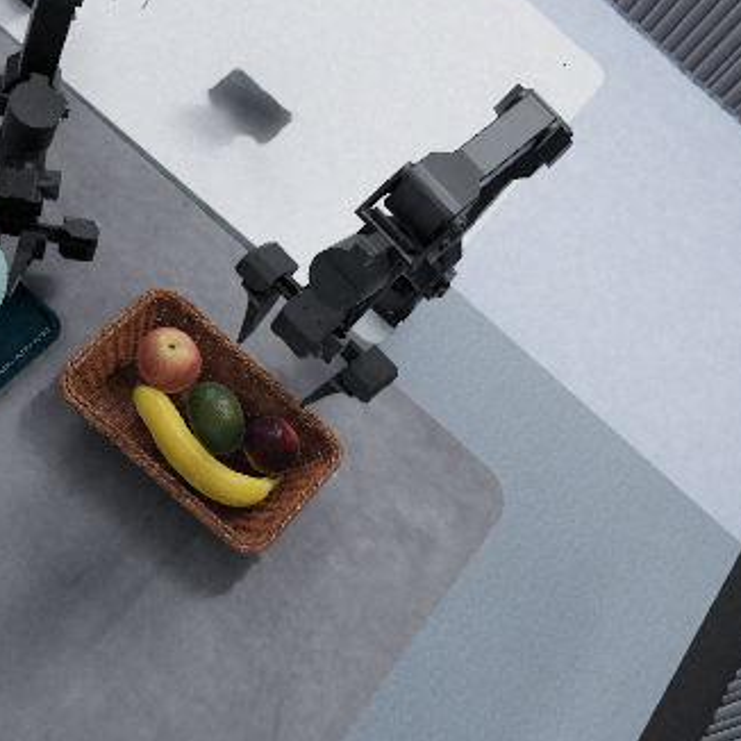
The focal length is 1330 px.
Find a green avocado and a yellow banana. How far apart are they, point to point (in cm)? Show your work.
Green avocado: at (212, 405), depth: about 149.5 cm
Yellow banana: at (196, 469), depth: about 148.2 cm
Difference across the image: about 7.3 cm
Depth difference = 149.5 - 148.2 = 1.3 cm
Total distance = sqrt(difference across the image^2 + depth difference^2) = sqrt(7.3^2 + 1.3^2) = 7.4 cm
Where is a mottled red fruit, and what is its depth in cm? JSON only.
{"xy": [171, 362], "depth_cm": 148.3}
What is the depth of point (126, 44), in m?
1.732
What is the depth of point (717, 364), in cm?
301.9
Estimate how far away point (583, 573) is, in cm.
263.8
